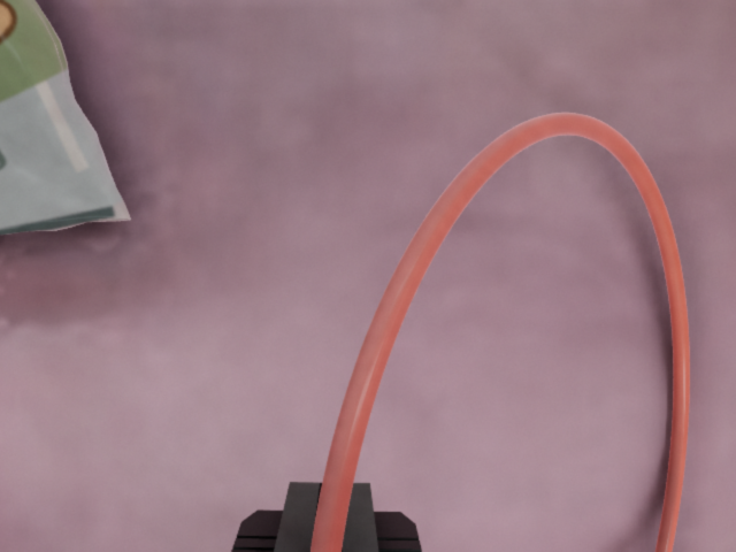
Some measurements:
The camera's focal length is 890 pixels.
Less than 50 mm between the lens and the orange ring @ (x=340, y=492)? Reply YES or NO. NO
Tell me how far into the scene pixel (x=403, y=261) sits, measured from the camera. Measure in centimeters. 12.1 cm
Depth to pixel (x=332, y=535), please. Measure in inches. 4.3 in
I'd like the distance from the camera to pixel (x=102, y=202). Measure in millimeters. 203 mm
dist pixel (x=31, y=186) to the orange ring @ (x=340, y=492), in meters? 0.122 m
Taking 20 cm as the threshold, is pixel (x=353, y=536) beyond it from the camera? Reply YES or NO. NO
